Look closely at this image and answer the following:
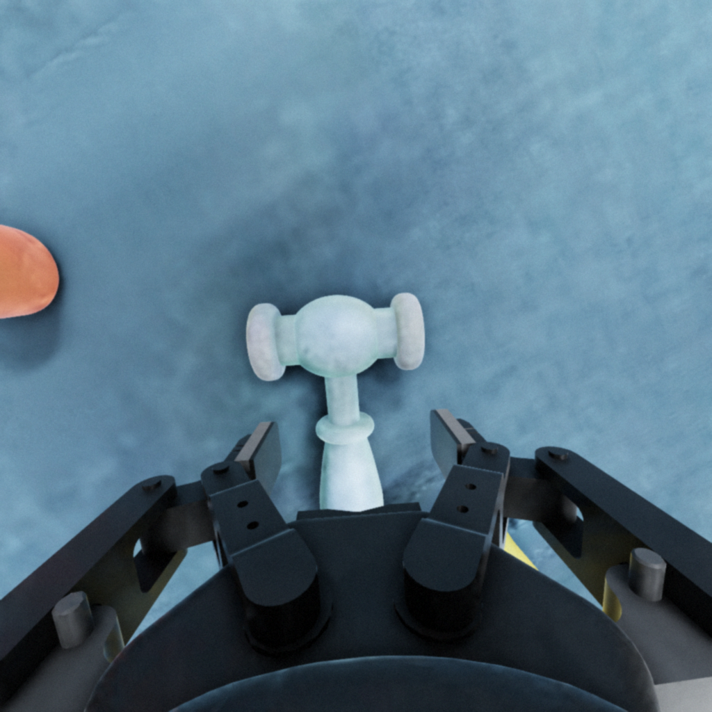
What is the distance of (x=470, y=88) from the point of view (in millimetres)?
148

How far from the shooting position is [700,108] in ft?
0.498

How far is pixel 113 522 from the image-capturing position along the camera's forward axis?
0.084m

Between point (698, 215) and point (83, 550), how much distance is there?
264 millimetres

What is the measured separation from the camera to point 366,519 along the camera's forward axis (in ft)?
0.263

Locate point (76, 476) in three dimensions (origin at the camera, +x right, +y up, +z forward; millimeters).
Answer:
(-149, -64, 180)

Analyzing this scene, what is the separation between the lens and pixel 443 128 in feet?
0.496

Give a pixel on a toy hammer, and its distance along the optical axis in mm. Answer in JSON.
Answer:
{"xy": [321, 347], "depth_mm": 135}

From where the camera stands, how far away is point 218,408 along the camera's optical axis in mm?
174

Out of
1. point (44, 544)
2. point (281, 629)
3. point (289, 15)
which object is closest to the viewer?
point (281, 629)

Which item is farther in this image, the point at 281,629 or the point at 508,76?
the point at 508,76

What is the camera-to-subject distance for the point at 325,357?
136 millimetres

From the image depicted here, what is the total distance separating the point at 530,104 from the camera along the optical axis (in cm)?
15.0

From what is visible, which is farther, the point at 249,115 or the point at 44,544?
the point at 44,544

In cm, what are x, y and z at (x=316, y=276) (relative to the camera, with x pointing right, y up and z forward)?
(-1.9, 3.8, 16.3)

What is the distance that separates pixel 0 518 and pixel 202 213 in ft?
0.649

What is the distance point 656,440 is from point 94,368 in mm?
297

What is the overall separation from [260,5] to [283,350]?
0.144 m
